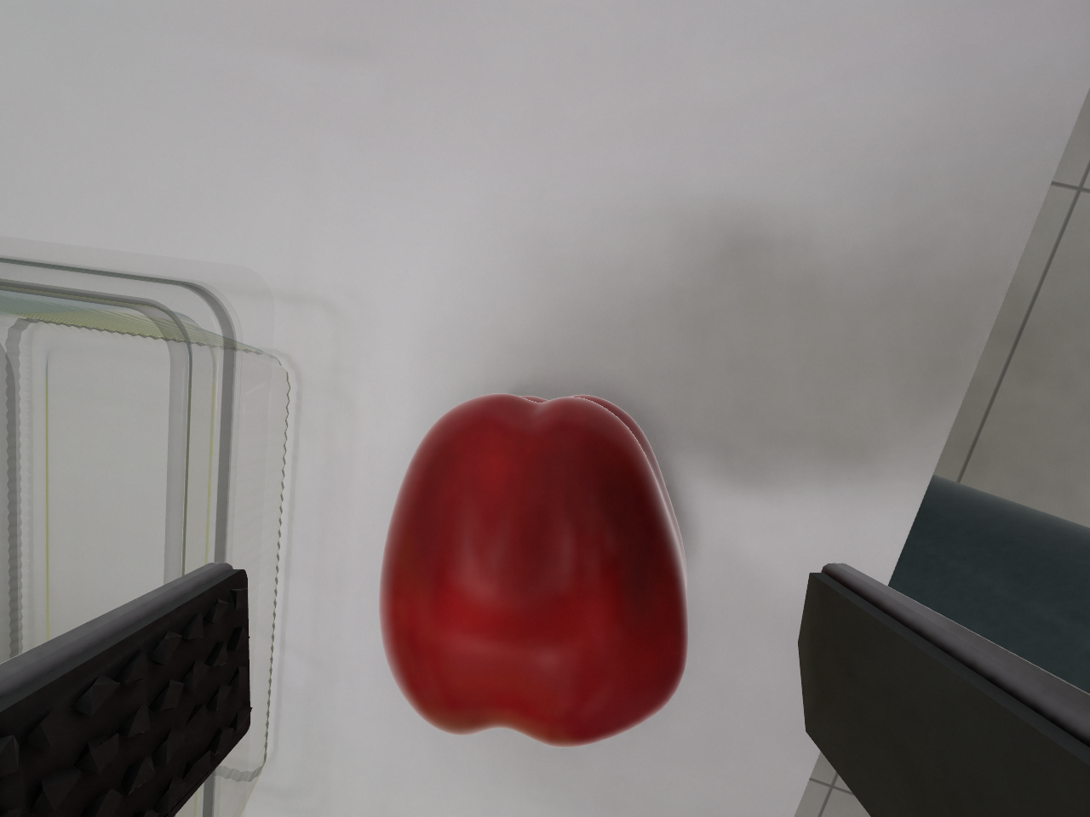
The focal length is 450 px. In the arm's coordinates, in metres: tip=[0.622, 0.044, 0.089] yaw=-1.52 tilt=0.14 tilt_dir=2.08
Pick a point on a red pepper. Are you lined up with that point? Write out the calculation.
Red pepper: at (529, 568)
Spot straight below the gripper: (545, 579)
Offset right in the picture ~ -0.004 m
Offset up in the picture ~ 0.001 m
Picture right, in the arm's axes = (cos(yaw), sin(yaw)) = (cos(-1.52), sin(-1.52)) = (0.051, -0.999)
Picture up, in the arm's axes = (-sin(yaw), cos(yaw)) = (0.999, 0.051)
Move = offset right * picture right + offset up * picture up = -0.004 * (0.051, -0.999) + 0.001 * (0.999, 0.051) = (0.001, 0.004) m
Target = tip + move = (0.622, 0.044) + (0.001, 0.004) = (0.623, 0.048) m
Length of the move = sqrt(0.001**2 + 0.004**2) = 0.004 m
Lined up (within 0.02 m)? 0.004 < 0.02, so yes
